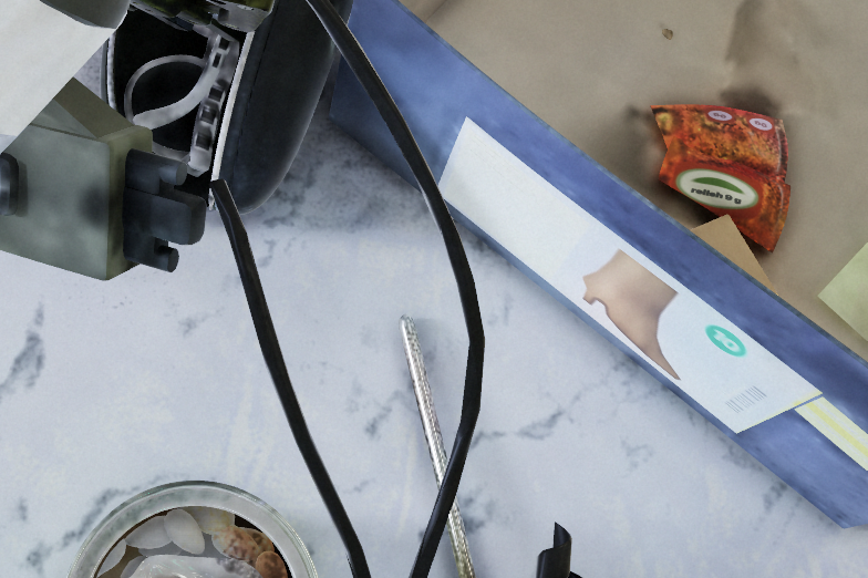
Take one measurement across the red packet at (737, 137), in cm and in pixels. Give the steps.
Real size ~ 6.1 cm
Edge pixels: (653, 112), (788, 152)
Size in the image = sqrt((788 - 653)**2 + (152 - 112)**2) = 141 px
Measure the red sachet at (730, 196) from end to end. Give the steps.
Real size ~ 5.6 cm
Edge pixels: (662, 166), (784, 220)
Size in the image = sqrt((784 - 662)**2 + (220 - 166)**2) = 133 px
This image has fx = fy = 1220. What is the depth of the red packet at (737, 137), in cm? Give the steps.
Distance = focal length * real size / size in the image = 1220 * 6.1 / 141 = 52.8 cm
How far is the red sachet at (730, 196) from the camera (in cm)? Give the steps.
Distance = focal length * real size / size in the image = 1220 * 5.6 / 133 = 51.4 cm
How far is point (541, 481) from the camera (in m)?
0.483
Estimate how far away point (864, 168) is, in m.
0.543
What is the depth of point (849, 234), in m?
0.530
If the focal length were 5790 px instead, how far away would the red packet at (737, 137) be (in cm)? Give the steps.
Distance = focal length * real size / size in the image = 5790 * 6.1 / 141 = 250.5 cm
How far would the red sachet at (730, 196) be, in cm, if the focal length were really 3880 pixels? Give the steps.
Distance = focal length * real size / size in the image = 3880 * 5.6 / 133 = 163.4 cm
